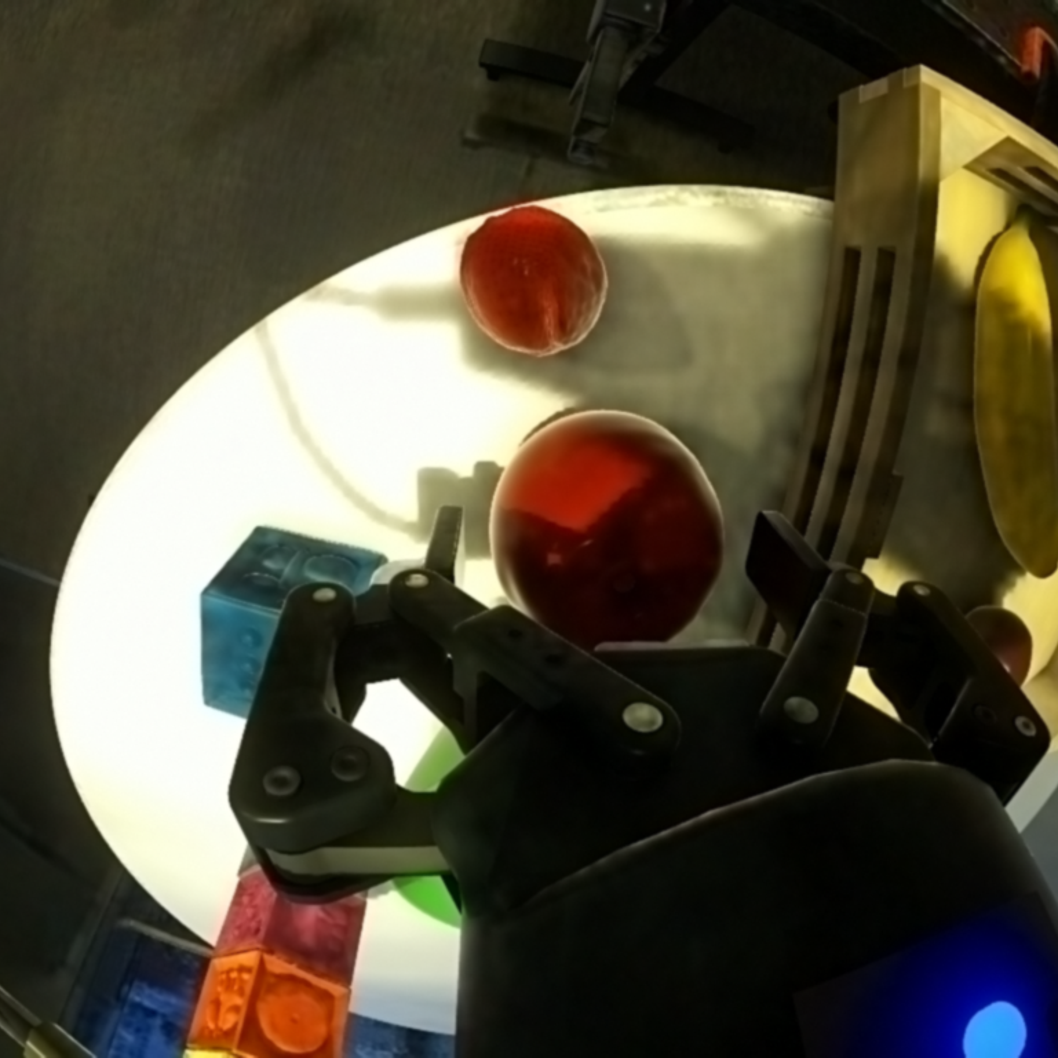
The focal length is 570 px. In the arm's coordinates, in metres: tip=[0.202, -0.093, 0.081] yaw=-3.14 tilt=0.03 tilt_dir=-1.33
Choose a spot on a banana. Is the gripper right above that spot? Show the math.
Banana: at (1003, 415)
Going straight down, the gripper lands at: (593, 484)
Gap right in the picture: about 0.165 m
Gap up in the picture: about 0.047 m
Picture right, in the arm's axes = (cos(yaw), sin(yaw)) = (cos(-3.14), sin(-3.14)) = (-1.000, -0.002)
Picture up, in the arm's axes = (-sin(yaw), cos(yaw)) = (0.002, -1.000)
Move = gap right * picture right + gap up * picture up = 0.165 * (-1.000, -0.002) + 0.047 * (0.002, -1.000) = (-0.165, -0.047) m
Target = tip + move = (0.202, -0.093) + (-0.165, -0.047) = (0.037, -0.140) m
Distance to move = sqrt((-0.165)^2 + (-0.047)^2) = 0.172 m
Lined up (within 0.02 m)? 0.172 >= 0.02, so no
